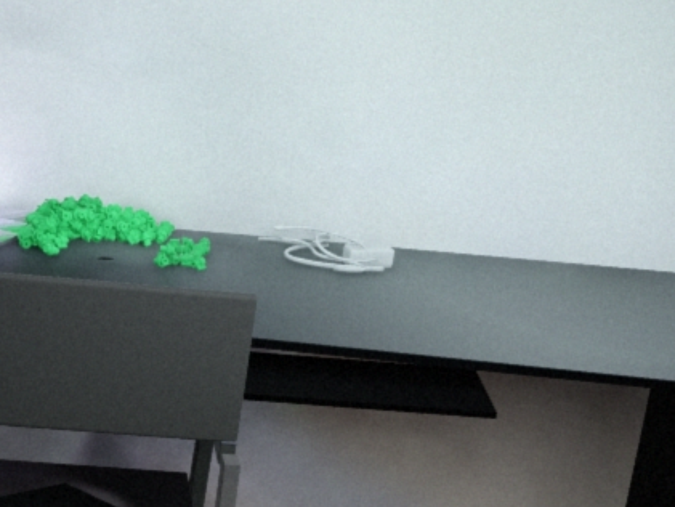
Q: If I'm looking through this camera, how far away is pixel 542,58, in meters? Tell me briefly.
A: Around 3.17 metres.
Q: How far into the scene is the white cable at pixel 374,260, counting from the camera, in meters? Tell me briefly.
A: Maybe 3.13 metres.
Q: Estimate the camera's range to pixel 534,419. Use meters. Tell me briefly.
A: It's about 3.38 metres away.
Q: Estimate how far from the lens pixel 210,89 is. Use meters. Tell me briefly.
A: That's 3.11 metres.
